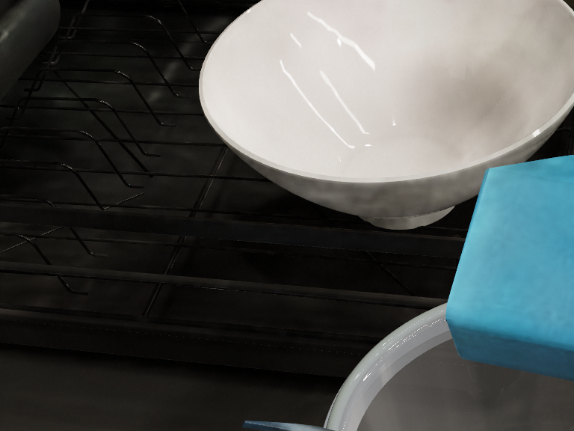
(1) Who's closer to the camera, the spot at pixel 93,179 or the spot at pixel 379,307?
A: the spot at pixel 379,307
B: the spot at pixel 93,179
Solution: A
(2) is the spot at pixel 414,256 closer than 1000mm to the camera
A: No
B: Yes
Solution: B
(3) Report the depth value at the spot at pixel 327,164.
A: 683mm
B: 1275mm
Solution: A
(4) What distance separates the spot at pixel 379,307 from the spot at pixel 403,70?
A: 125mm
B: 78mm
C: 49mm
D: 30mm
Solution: A
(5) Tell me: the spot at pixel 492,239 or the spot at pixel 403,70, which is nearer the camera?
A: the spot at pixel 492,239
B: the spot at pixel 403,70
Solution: A
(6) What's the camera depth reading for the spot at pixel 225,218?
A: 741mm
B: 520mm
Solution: A
